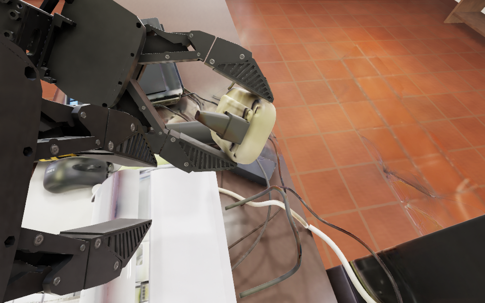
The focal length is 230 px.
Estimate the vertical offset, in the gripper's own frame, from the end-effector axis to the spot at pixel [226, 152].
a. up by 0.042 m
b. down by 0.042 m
a. up by 0.042 m
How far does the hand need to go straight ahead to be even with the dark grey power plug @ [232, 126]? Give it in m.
0.005 m
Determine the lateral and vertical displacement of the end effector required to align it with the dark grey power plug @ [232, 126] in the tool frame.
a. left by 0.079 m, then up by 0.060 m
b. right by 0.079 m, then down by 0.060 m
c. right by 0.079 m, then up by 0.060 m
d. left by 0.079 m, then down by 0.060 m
c. right by 0.079 m, then up by 0.060 m
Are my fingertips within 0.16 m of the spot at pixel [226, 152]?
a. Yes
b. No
a. Yes
